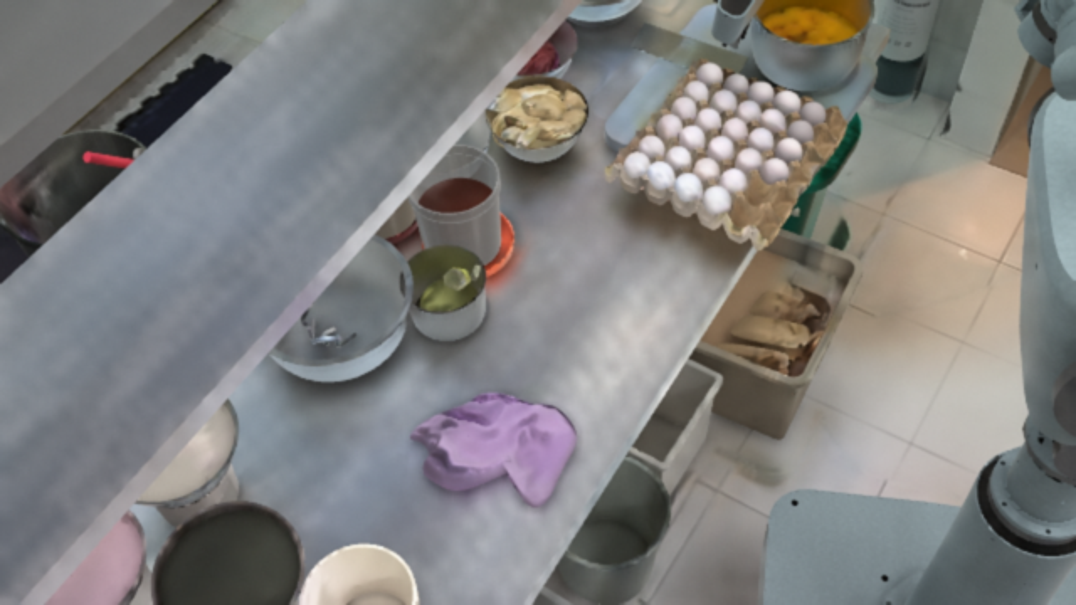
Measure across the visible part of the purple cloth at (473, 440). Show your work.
True size ≈ 22.3 cm
Opposite edges: (413, 428), (567, 460)
Size in pixels = √((567 − 413)² + (460 − 428)²) = 157 px
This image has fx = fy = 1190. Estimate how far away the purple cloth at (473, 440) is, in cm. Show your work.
Depth = focal length × true size ÷ size in pixels = 1190 × 22.3 ÷ 157 = 169.0 cm
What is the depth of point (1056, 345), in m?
1.102
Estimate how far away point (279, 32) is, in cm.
151.4
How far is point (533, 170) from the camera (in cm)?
198.7
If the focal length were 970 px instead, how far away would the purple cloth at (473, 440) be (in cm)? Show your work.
Depth = focal length × true size ÷ size in pixels = 970 × 22.3 ÷ 157 = 137.8 cm
